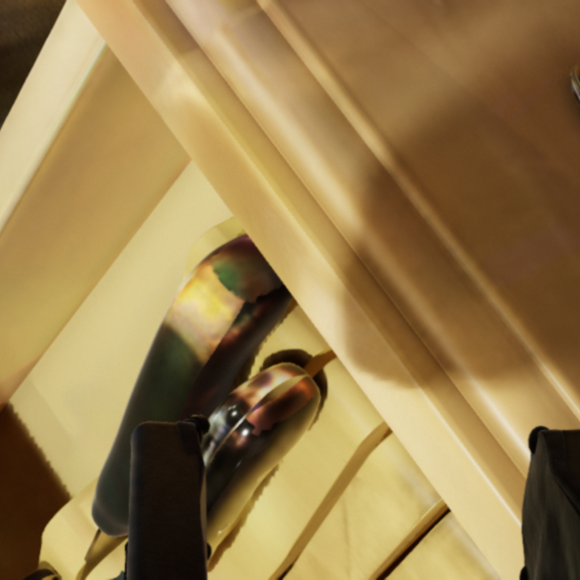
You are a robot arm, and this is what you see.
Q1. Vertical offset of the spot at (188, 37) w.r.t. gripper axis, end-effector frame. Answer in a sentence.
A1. In the eye-in-hand camera, the up/down gap between the gripper's aim and the spot at (188, 37) is 45 mm up.

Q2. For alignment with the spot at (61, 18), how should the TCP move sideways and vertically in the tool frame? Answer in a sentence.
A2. Getting the TCP in line with the spot at (61, 18) takes 48 mm to the left and 41 mm up.

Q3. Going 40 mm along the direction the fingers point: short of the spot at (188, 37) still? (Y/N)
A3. Y

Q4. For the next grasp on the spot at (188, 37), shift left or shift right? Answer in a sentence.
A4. Relative to my fingers, the spot at (188, 37) is on my left.

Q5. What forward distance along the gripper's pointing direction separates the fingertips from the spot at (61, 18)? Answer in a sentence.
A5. For the fingertips to be even with the spot at (61, 18), the arm must advance 148 mm.

